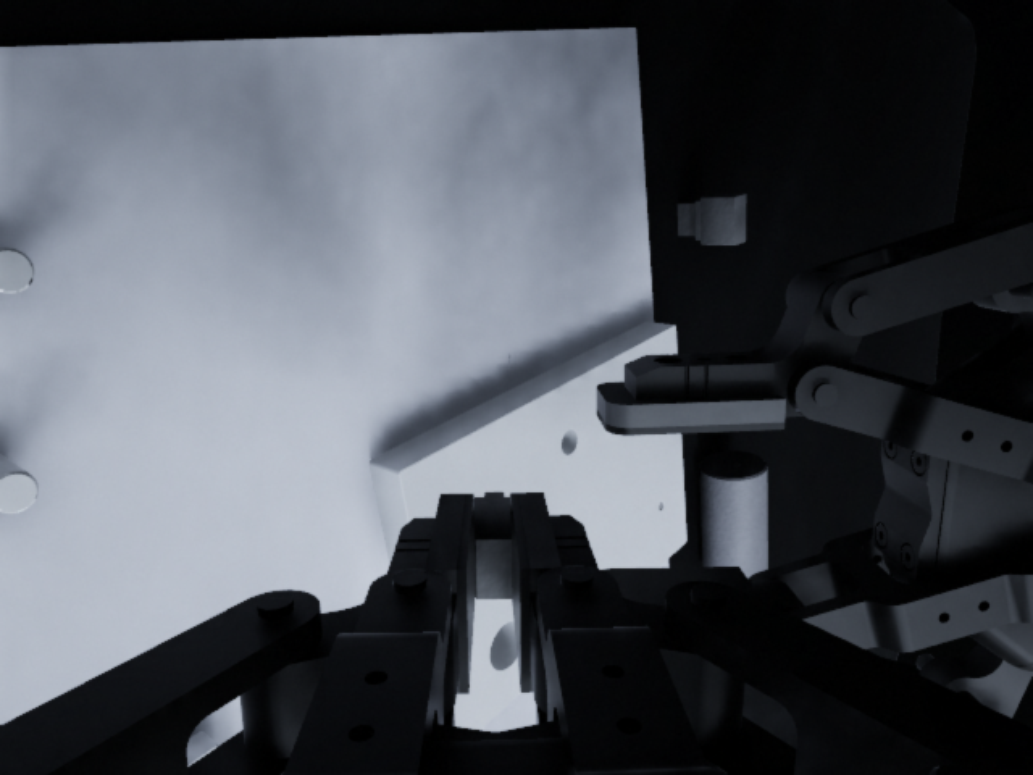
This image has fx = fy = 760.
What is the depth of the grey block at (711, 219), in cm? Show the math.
Actual size ≈ 3.0 cm
Edges: (677, 219), (745, 219)
Size in the image = 745 - 677 = 68 px
Distance = focal length * actual size / size in the image = 760 * 3.0 / 68 = 33.5 cm
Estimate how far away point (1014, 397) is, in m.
0.164
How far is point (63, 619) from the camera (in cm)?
16.8
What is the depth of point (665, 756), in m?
0.070
